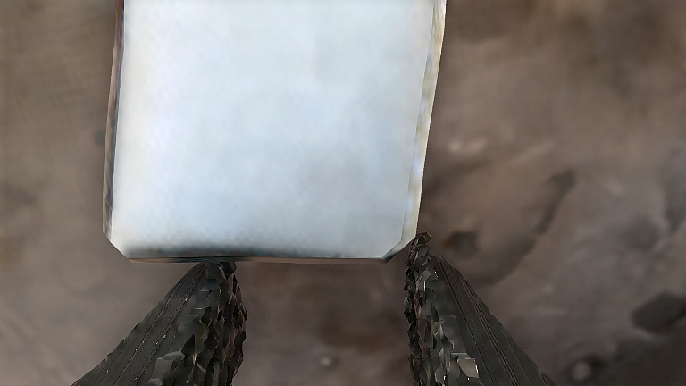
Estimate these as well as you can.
How far does the spot at pixel (165, 251) lie from the point of view of this shot?
Answer:
Its depth is about 79 mm.
How far does the spot at pixel (593, 202) lie from the point of view of this shot?
Answer:
Its depth is about 118 mm.
How far does the spot at pixel (362, 123) lie from the point of view of this shot?
Answer:
Its depth is about 73 mm.
How far does the spot at pixel (202, 381) lie from the point of view of this shot?
Answer:
Its depth is about 83 mm.
How far does the spot at pixel (547, 314) lie from the point of view of this shot?
Answer:
Its depth is about 126 mm.
